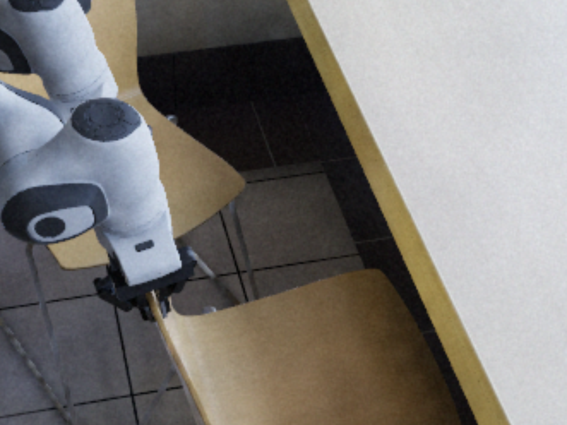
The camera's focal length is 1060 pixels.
Euclidean distance the surface at (131, 372) to the surface at (96, 199) = 123cm
range to the brown wooden chair at pixel (370, 401) = 168cm
the surface at (310, 206) camera range = 265cm
depth at the surface at (555, 225) = 158cm
d(the brown wooden chair at pixel (370, 401), the surface at (110, 403)) = 73cm
Distance (the surface at (310, 206), the surface at (555, 225)) = 112cm
distance from camera to the surface at (131, 372) = 225cm
distance from the surface at (329, 60) to the surface at (292, 89) = 106cm
